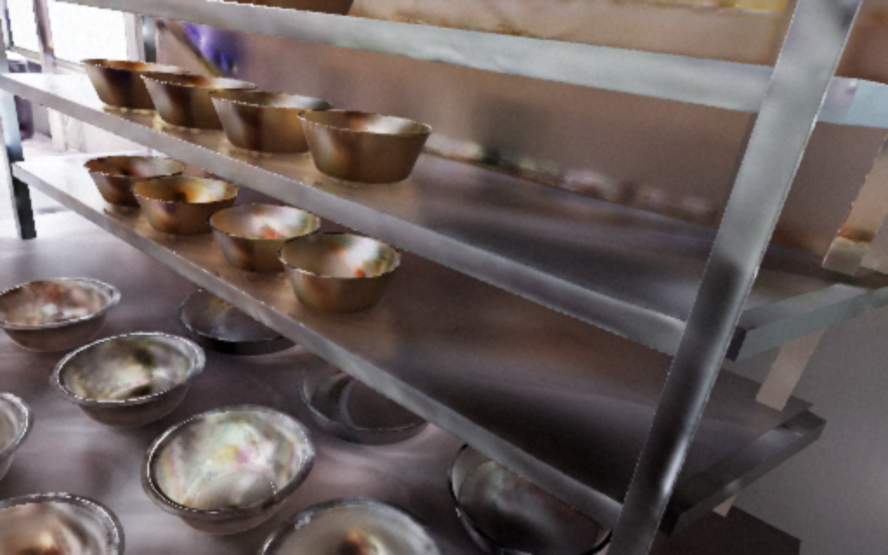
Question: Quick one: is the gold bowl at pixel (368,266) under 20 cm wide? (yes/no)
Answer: Yes.

